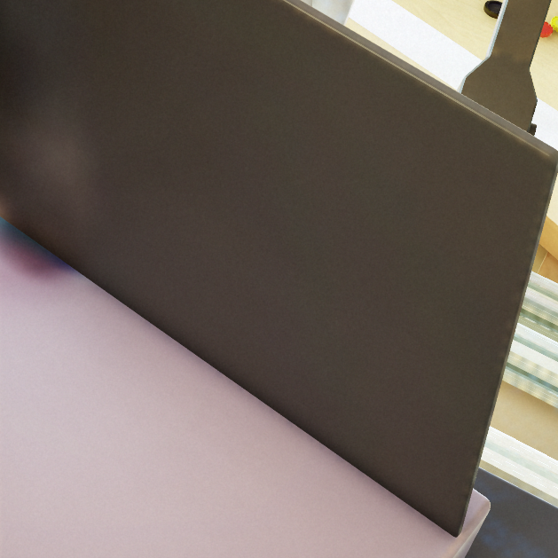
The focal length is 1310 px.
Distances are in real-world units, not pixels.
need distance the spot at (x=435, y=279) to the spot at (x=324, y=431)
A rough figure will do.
Around 6 inches, point to point.
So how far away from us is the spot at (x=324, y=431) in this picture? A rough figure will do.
Roughly 31 inches.
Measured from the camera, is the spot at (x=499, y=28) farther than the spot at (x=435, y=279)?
Yes.
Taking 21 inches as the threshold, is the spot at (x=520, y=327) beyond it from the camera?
Yes.
